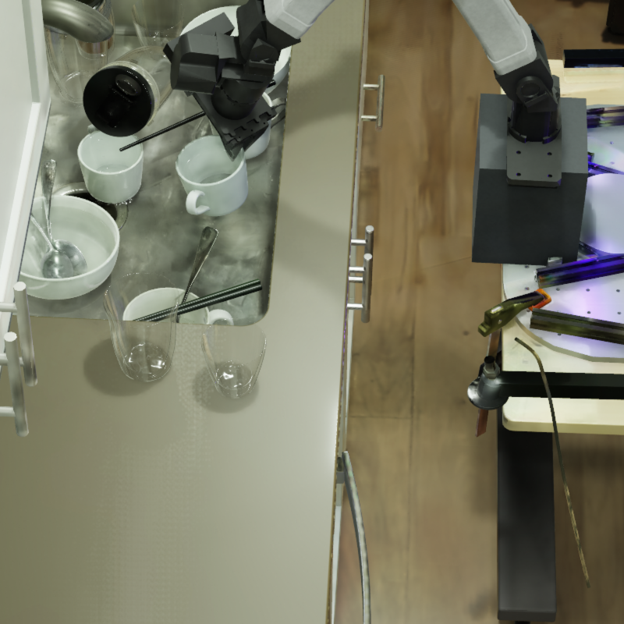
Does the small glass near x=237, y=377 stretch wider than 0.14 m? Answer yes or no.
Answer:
no
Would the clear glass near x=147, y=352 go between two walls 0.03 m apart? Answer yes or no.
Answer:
no
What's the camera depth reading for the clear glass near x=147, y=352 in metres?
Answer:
2.84 m
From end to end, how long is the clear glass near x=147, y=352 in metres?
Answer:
0.13 m
